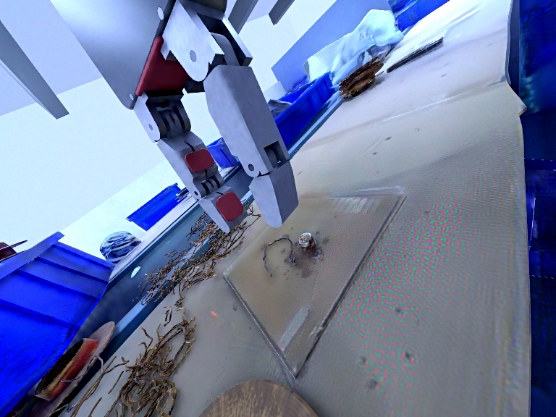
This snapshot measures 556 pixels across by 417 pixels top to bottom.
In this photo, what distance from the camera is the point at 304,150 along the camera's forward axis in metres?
0.480

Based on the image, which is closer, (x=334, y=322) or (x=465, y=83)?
(x=334, y=322)

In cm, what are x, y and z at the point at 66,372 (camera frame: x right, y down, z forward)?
(-30.3, 23.5, 25.4)

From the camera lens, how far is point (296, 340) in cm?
13.3

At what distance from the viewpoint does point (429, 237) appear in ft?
0.446

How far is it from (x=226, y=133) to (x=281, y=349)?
0.168 meters

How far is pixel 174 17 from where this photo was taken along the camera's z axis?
0.106 m

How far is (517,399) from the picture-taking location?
0.072 m

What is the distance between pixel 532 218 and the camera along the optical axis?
1.846 feet

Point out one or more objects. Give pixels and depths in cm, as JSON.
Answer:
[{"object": "clear plastic square", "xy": [333, 225], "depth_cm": 20.1}, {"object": "slim dark rod", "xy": [402, 60], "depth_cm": 54.8}]

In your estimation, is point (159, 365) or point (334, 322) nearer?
point (334, 322)

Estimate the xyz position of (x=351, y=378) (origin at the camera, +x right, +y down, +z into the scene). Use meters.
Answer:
(0.043, 0.099, 0.103)

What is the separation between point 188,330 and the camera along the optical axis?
212mm

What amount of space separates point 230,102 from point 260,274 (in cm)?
17.5

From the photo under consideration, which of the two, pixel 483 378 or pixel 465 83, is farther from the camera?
pixel 465 83

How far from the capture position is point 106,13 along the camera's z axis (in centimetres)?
12.9

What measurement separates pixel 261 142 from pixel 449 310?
0.156 metres

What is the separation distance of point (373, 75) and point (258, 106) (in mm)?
633
